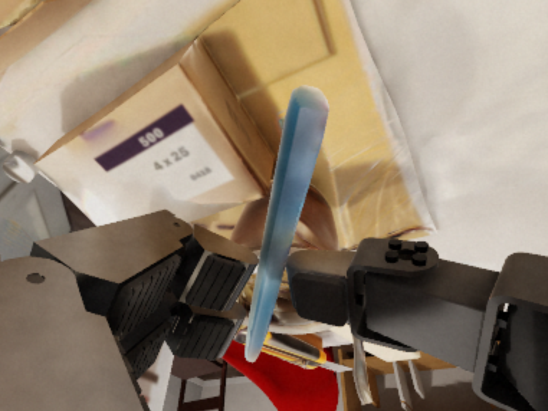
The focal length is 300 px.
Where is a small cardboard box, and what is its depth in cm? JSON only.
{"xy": [215, 167], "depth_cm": 19.3}
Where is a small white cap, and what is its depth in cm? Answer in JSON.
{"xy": [16, 160], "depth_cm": 25.2}
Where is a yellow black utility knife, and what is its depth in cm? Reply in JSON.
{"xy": [291, 344], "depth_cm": 38.7}
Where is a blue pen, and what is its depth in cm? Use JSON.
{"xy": [292, 145], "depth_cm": 7.3}
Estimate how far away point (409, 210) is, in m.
0.259
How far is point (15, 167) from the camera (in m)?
0.252
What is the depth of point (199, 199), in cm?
21.4
